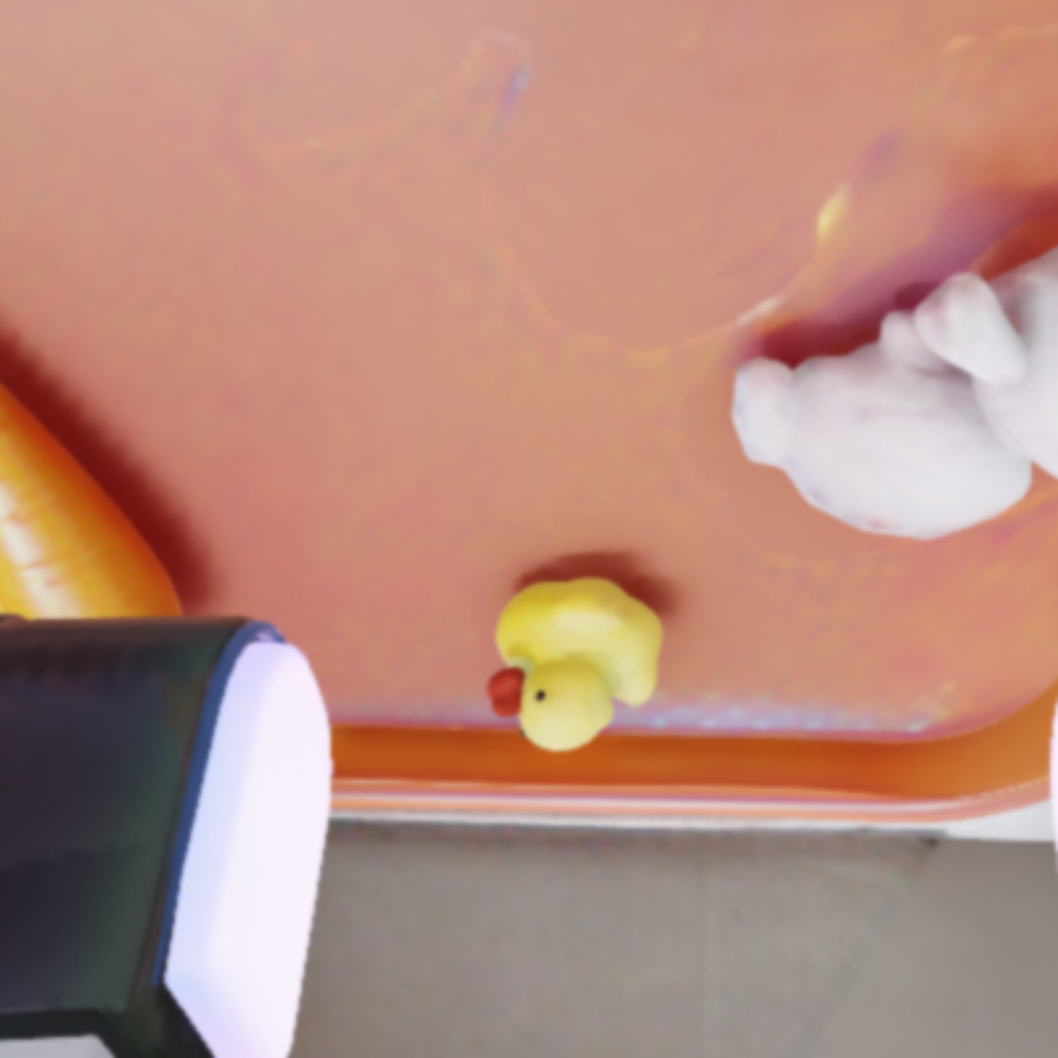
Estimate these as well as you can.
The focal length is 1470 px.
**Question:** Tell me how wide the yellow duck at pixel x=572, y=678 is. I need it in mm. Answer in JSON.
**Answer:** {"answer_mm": 30}

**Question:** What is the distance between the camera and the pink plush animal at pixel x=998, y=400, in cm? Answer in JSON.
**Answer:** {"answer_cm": 21.4}

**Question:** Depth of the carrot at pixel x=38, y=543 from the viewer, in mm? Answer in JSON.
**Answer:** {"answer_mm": 244}

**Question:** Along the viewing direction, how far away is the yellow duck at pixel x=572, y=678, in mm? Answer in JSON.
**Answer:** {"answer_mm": 270}

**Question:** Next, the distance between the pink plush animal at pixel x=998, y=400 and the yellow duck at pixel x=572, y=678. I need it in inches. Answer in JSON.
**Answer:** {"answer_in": 4.1}

